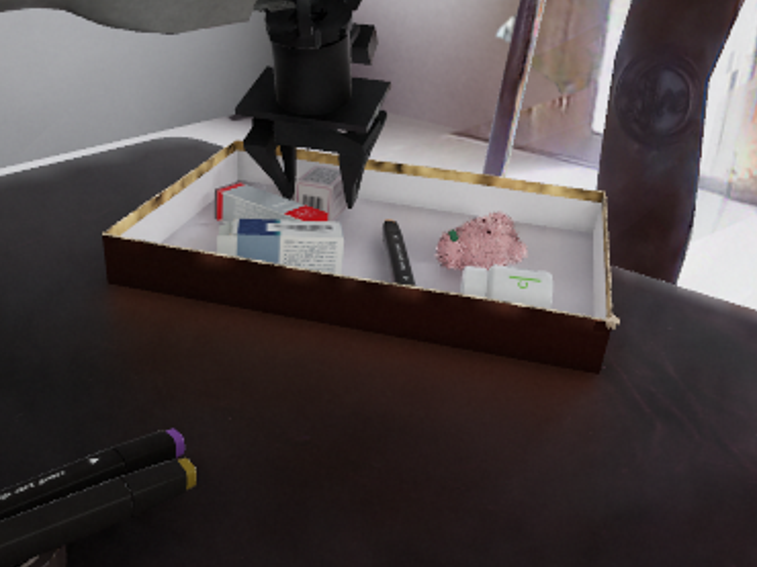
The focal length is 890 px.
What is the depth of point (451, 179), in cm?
75.3
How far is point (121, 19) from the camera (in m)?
0.519
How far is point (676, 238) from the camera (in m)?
1.000
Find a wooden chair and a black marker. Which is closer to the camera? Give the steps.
Wooden chair: pixel (688, 15), depth ≈ 97.6 cm
Black marker: pixel (5, 551), depth ≈ 32.1 cm
Depths: 32.1 < 97.6
Answer: black marker
